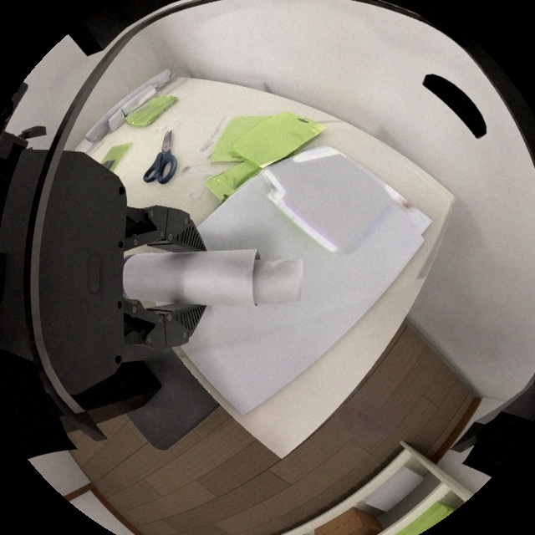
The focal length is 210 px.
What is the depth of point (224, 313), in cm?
26.9
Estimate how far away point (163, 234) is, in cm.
12.6
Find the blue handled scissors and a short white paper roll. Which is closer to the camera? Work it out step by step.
Blue handled scissors: at (160, 165), depth ≈ 36.9 cm
Short white paper roll: at (225, 274), depth ≈ 15.8 cm
Comparison: 15.8 < 36.9
Closer: short white paper roll
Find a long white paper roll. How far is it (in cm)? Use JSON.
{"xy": [159, 78], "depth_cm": 51.4}
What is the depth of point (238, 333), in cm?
26.0
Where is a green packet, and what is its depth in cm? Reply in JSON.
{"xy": [119, 153], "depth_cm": 42.1}
